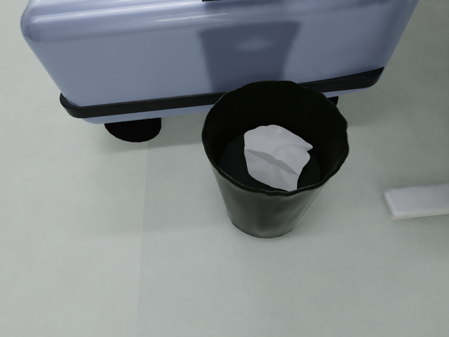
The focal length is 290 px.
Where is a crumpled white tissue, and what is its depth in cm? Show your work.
Pixel: (271, 154)
Edge pixels: (244, 143), (302, 167)
Apparent size = sqrt((302 - 244)**2 + (167 - 143)**2) = 63 px
Actual size ~ 12.5 cm
Distance = focal length * actual size / apparent size = 290 * 12.5 / 63 = 57.5 cm
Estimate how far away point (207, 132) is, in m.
0.522
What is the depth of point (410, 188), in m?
0.685
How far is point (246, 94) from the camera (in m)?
0.570
